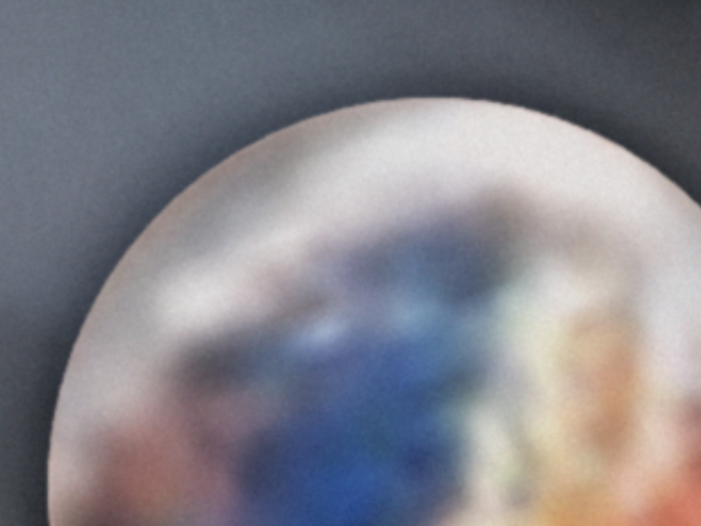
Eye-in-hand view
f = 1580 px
I'd like the distance from the camera to the small round button badge at pixel column 454, row 338.
A: 22.9 cm
B: 12.4 cm
C: 3.6 cm
D: 6.7 cm
B

Estimate the camera's range to pixel column 413, row 105.
A: 7.9 cm
B: 12.8 cm
B

From this vantage point, how far off is pixel column 133, row 502?
A: 18.2 cm
B: 12.4 cm
B

How far away does pixel column 105, row 385 sit from the point where this was shot?
A: 2.7 cm
B: 5.8 cm
C: 12.5 cm
C

Guess how far pixel column 331, row 160 is from the lens.
A: 7.1 cm
B: 12.6 cm
B

How far does the camera sit from pixel column 613, row 21?
A: 44.7 cm
B: 13.9 cm
C: 24.9 cm
B

How far away does pixel column 17, row 440 sit from the point where this was shot?
A: 23.7 cm
B: 4.3 cm
C: 13.4 cm
D: 7.6 cm
C

